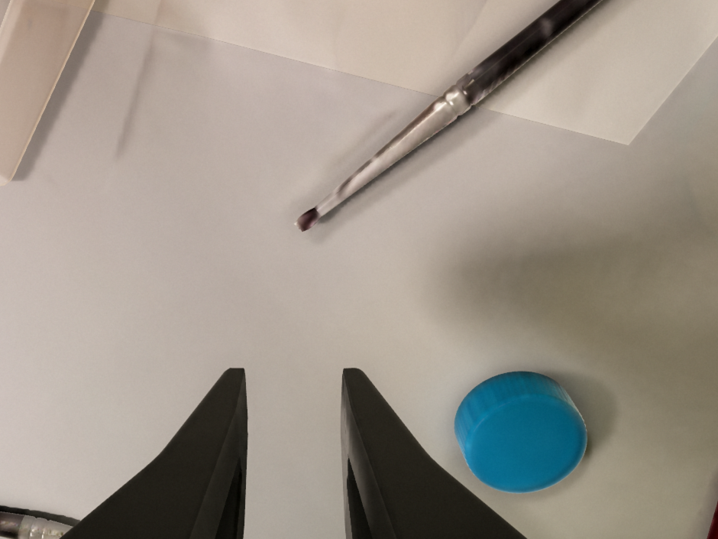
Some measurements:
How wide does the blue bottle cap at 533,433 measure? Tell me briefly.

My estimate is 1.2 inches.

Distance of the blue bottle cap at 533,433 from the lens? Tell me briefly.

6.6 inches from the camera.

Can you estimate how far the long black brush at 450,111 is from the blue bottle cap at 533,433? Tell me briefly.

My estimate is 3.2 inches.

